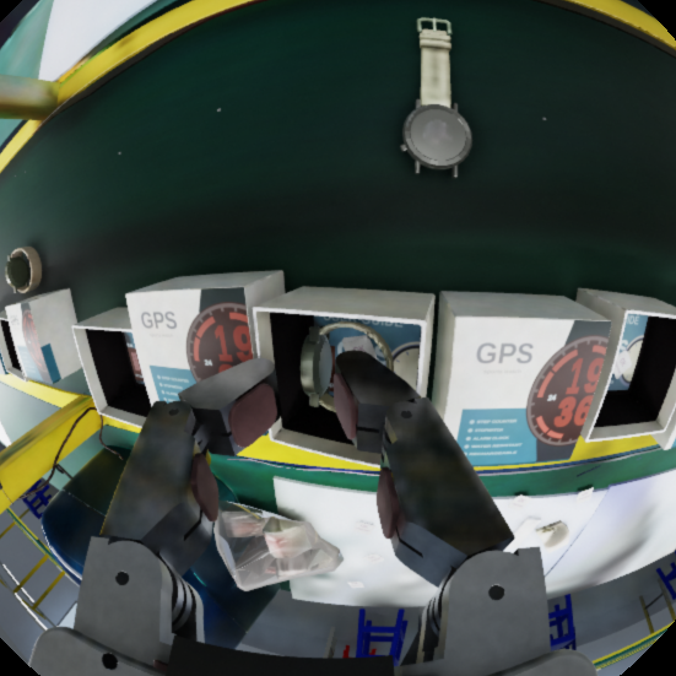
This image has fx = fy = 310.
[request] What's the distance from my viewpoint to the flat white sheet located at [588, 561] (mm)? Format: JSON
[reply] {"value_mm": 272}
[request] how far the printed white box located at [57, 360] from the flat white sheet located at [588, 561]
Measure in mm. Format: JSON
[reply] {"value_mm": 768}
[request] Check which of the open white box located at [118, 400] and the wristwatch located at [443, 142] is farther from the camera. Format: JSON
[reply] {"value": "open white box"}
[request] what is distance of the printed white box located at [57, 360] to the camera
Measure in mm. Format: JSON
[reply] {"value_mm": 256}
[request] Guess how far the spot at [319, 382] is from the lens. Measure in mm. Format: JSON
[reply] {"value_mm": 195}
